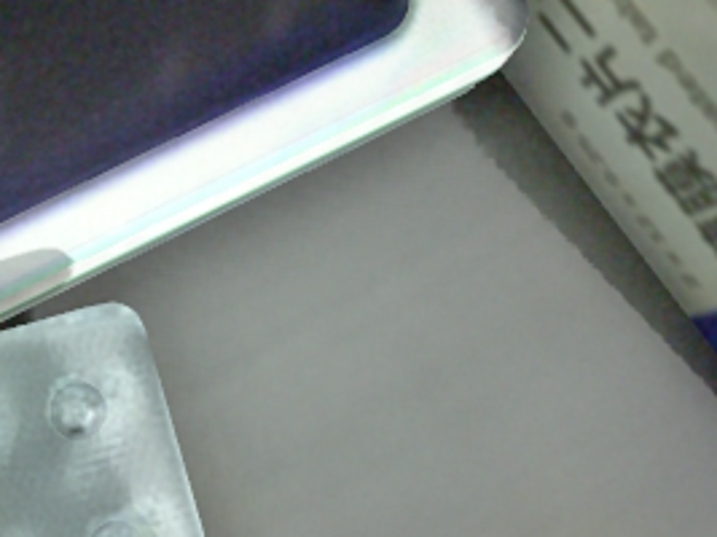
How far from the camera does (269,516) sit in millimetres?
134

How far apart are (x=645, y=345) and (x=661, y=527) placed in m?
0.03

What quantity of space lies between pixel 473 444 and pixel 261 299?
0.04 meters

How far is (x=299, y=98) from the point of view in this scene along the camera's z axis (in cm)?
12.6

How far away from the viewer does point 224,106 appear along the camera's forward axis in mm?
124

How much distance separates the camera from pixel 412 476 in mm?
139

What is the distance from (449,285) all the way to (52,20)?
0.07 meters

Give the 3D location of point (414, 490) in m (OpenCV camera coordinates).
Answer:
(0.007, 0.031, 0.139)

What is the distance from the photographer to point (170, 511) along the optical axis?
10.4 centimetres

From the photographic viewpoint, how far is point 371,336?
5.59 inches

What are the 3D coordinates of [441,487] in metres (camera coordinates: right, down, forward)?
(0.011, 0.030, 0.140)

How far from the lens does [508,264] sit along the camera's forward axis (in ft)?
0.48

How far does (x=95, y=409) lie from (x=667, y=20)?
7.9cm

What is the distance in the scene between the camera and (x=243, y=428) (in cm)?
13.6

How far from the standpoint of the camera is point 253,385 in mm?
137

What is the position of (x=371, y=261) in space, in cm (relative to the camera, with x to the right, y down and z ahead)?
(0.1, -0.1, 14.4)
